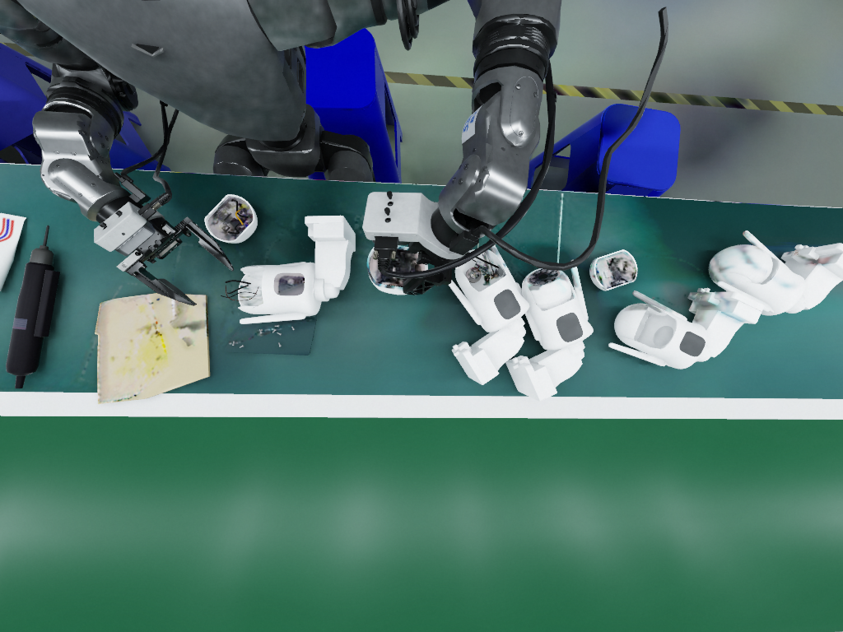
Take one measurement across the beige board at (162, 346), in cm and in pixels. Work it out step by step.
True size ~ 18.1 cm
Opposite edges: (98, 349), (208, 344)
Size in pixels = sqrt((208 - 98)**2 + (349 - 344)**2) = 110 px
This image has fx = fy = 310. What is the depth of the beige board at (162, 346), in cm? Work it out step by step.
Depth = focal length * true size / size in pixels = 310 * 18.1 / 110 = 51.0 cm
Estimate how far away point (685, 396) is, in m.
0.59
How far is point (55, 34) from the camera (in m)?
0.33
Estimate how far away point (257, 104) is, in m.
0.38
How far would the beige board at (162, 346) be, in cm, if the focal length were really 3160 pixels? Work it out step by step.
Depth = focal length * true size / size in pixels = 3160 * 18.1 / 110 = 520.0 cm
